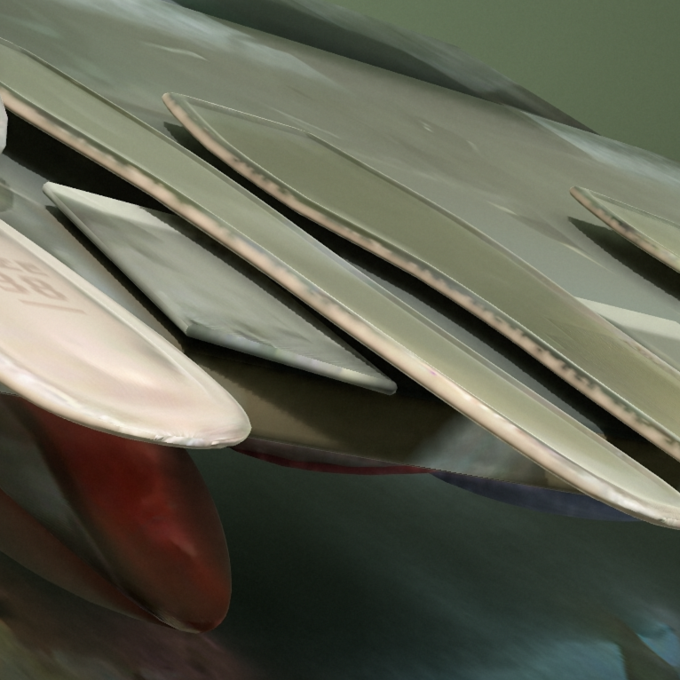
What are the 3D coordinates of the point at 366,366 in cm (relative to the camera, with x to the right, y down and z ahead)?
(0.6, 0.6, 60.2)

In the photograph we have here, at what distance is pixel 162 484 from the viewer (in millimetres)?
1866

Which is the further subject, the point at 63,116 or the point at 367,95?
the point at 367,95

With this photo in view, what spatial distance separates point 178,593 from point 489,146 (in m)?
0.748

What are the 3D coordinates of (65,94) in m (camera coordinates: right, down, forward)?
(-0.070, -0.063, 0.700)

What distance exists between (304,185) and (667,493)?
0.579ft

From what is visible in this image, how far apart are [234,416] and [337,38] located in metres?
0.642

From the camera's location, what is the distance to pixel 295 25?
3.659 ft

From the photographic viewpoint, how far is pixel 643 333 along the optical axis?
78.4 cm

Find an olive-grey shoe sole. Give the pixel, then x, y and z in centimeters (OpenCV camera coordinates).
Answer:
(578, 344), at (6.2, 0.1, 71.2)

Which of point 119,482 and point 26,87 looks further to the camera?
point 119,482

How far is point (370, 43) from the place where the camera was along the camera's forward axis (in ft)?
3.824

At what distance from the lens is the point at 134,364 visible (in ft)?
1.650

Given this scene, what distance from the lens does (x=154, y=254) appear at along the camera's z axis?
610 millimetres

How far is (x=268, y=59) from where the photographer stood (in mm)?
991

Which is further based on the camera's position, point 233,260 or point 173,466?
point 173,466

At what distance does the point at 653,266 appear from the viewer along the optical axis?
94.4 cm

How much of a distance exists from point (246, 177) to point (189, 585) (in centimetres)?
103.7

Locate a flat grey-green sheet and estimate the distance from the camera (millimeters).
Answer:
[216, 299], 597 millimeters
